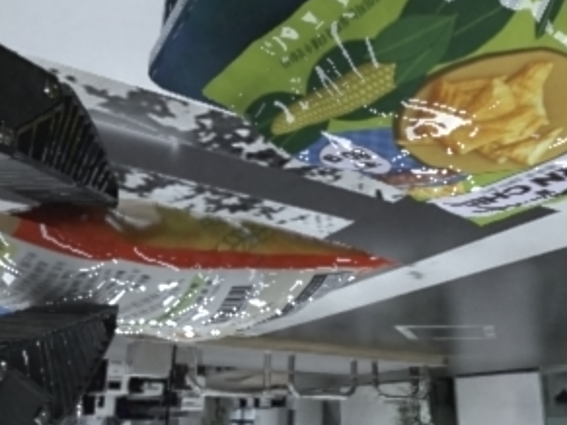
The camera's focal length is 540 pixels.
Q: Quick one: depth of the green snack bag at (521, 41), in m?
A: 0.201m
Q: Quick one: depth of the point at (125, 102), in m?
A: 2.007m
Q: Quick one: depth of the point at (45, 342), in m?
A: 0.144m
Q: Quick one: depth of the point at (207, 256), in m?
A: 0.194m
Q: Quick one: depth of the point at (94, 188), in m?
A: 0.173m
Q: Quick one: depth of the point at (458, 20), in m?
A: 0.197m
